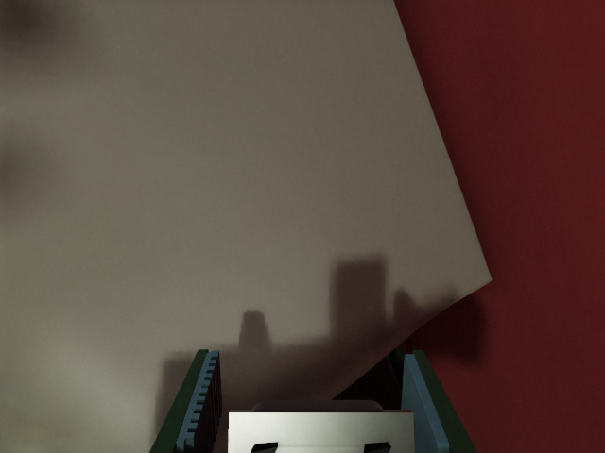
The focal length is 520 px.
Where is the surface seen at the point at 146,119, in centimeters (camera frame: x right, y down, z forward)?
(-7.5, -5.2, 25.2)

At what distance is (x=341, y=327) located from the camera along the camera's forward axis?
0.269m

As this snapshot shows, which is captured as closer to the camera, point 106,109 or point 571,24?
point 106,109

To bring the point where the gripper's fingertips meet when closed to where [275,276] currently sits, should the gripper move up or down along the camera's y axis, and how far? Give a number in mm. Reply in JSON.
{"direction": "up", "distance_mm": 29}

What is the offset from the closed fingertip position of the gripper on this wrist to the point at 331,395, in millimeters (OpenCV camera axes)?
(11, 27, 69)

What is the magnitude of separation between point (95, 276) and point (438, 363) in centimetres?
34.8

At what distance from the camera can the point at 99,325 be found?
0.717 ft

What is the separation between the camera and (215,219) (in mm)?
257

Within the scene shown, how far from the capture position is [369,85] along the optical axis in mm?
357

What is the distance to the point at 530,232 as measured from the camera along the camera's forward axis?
1.236 feet

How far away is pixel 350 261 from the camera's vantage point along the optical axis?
0.965 ft

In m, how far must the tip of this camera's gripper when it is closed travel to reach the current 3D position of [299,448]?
0.106

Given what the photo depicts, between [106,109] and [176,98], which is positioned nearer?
[106,109]

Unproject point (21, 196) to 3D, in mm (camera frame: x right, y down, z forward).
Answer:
(-114, -12, 211)

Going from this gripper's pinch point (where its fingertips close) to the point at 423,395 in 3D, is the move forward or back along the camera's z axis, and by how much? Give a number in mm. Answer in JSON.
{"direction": "back", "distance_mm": 27}

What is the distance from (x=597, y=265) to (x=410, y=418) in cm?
32.6

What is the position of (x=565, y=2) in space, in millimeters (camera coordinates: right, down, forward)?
(162, -138, 321)

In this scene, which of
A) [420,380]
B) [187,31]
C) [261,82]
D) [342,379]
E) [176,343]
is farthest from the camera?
[261,82]

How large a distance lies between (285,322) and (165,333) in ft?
0.185

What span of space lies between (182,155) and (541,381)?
0.323m

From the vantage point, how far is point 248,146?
28.1 centimetres

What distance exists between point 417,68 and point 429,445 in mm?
316

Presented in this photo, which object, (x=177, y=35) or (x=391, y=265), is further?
(x=391, y=265)

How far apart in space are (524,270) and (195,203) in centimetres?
26.0

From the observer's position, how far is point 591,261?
35.0 cm

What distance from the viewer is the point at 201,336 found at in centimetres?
23.3

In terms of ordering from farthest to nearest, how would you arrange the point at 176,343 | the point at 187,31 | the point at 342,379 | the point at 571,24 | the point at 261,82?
the point at 571,24, the point at 261,82, the point at 187,31, the point at 342,379, the point at 176,343
